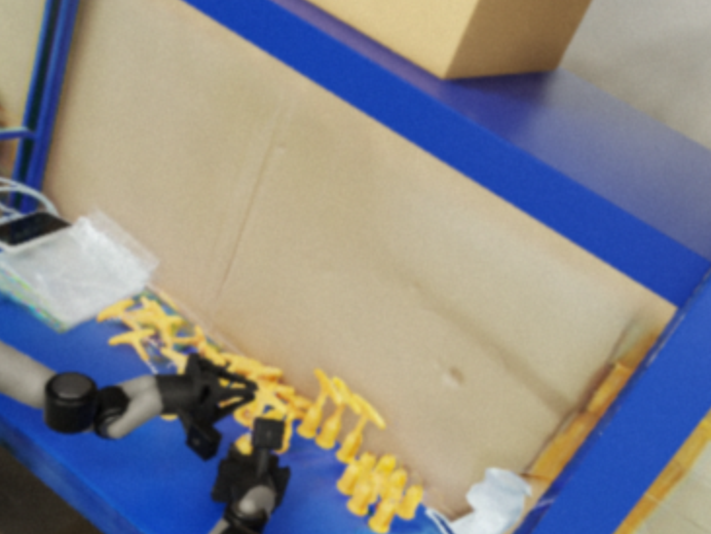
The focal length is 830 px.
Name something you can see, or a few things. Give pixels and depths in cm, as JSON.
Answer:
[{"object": "clear plastic bag", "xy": [106, 277], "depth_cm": 152.1}, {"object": "white plastic bag", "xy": [489, 521], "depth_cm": 125.8}, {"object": "phone", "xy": [36, 230], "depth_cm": 154.8}]

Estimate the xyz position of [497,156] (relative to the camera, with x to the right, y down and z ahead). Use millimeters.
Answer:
(121, -92, 711)

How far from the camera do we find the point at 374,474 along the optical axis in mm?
1279

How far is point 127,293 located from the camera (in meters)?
1.51

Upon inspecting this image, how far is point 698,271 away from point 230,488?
0.74 m

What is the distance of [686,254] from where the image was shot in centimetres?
64.6

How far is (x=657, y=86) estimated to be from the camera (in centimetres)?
138.3

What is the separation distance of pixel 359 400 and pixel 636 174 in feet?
2.21

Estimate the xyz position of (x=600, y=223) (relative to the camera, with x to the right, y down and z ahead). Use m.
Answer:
(0.200, -0.035, 0.677)

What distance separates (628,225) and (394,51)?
288 mm

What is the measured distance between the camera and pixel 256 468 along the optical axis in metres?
1.14

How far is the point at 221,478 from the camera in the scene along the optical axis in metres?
1.15

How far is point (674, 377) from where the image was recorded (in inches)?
24.91

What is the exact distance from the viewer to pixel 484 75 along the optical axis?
0.87m
